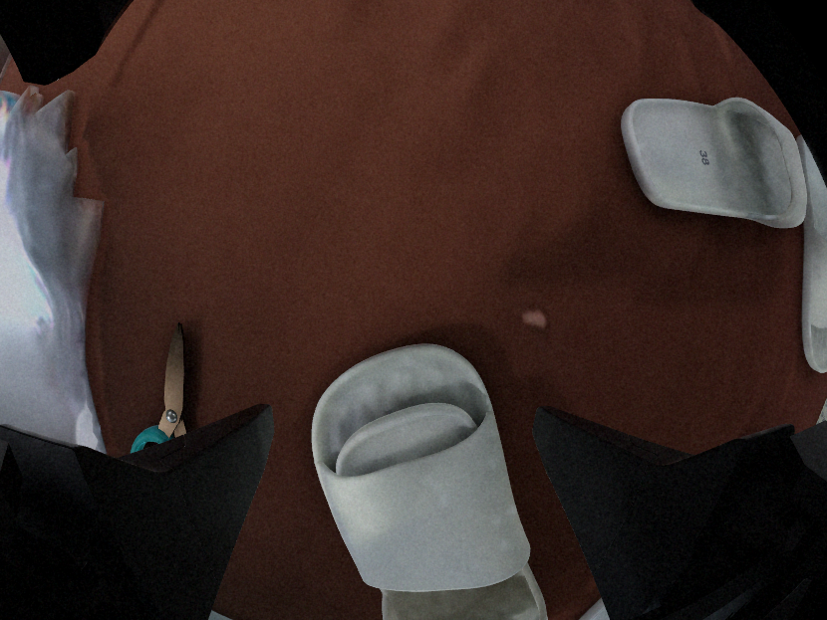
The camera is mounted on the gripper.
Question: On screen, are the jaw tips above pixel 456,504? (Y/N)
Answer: Y

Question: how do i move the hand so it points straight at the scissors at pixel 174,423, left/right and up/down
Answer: left by 134 millimetres / down by 45 millimetres

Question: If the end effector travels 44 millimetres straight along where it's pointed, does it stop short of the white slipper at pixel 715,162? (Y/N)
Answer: Y

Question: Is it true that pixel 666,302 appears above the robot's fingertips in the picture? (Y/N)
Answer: Y

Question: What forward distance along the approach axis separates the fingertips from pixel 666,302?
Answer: ~72 millimetres

